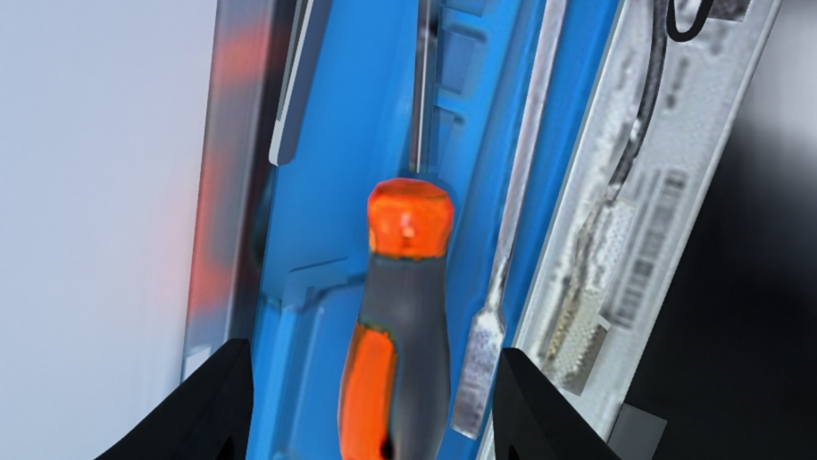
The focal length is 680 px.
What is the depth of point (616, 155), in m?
0.14
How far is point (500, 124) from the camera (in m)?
0.15
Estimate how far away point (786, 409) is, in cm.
13.3
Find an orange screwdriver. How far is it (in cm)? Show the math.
Pixel: (384, 393)
Edge pixels: (351, 334), (449, 347)
Size in pixels = √((449 − 351)² + (347 − 334)²) = 99 px
Real size ≈ 2.3 cm
Distance = focal length × real size ÷ size in pixels = 680 × 2.3 ÷ 99 = 15.8 cm
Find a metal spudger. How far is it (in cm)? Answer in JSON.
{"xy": [482, 339], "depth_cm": 16.0}
